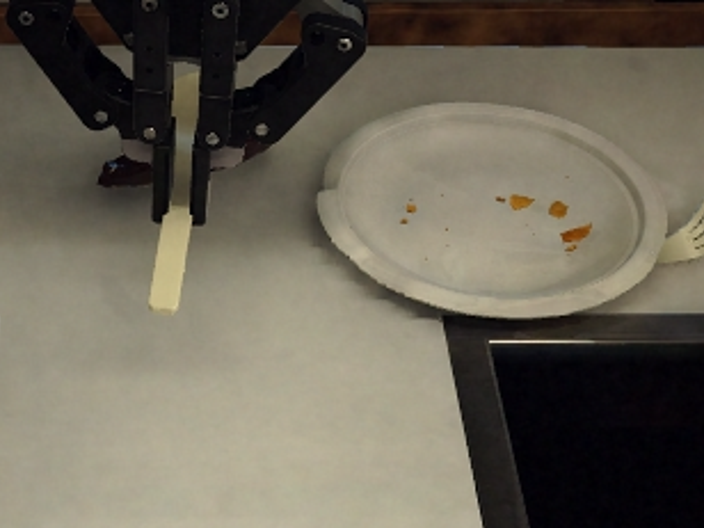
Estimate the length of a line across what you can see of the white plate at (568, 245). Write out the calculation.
Physical size ≈ 15.0 cm
Edges: (318, 210), (665, 210)
Size in pixels = 665 - 318 = 347 px
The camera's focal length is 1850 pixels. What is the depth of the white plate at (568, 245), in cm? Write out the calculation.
Depth = focal length * physical size / size in pixels = 1850 * 15.0 / 347 = 80.0 cm
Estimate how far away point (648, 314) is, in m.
0.765
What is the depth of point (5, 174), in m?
0.825
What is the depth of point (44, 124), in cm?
85.4
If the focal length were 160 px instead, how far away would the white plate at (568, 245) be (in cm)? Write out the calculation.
Depth = focal length * physical size / size in pixels = 160 * 15.0 / 347 = 6.9 cm
